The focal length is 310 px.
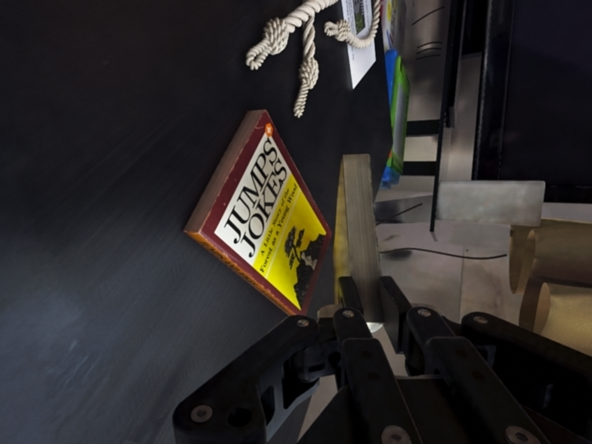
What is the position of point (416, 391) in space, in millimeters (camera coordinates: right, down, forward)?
(33, 46, 85)

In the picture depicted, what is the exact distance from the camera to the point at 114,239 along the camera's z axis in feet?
0.493

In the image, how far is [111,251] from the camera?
0.491 feet

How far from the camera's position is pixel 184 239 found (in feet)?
0.621

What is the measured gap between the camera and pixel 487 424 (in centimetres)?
6.8

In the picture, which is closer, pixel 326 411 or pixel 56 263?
pixel 326 411

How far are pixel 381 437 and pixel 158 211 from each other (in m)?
0.151

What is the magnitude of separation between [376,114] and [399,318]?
1.616ft

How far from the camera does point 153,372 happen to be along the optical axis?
17.7cm

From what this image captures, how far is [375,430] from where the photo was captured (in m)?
0.066

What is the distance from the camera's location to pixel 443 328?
109 millimetres

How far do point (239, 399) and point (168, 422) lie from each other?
0.148m

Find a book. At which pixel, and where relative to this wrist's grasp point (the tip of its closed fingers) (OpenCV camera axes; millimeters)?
(259,183), offset (-63, -66, 62)

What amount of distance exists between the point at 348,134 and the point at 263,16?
8.66 inches

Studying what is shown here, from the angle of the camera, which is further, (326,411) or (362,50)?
(362,50)

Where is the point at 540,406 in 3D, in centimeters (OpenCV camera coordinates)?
(7.6, 5.8, 9.7)

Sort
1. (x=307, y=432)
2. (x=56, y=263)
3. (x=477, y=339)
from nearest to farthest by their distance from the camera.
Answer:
(x=307, y=432) < (x=477, y=339) < (x=56, y=263)

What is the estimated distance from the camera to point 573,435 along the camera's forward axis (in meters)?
0.071

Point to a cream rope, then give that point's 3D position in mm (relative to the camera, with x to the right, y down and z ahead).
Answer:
(271, 45), at (-18, -132, 232)
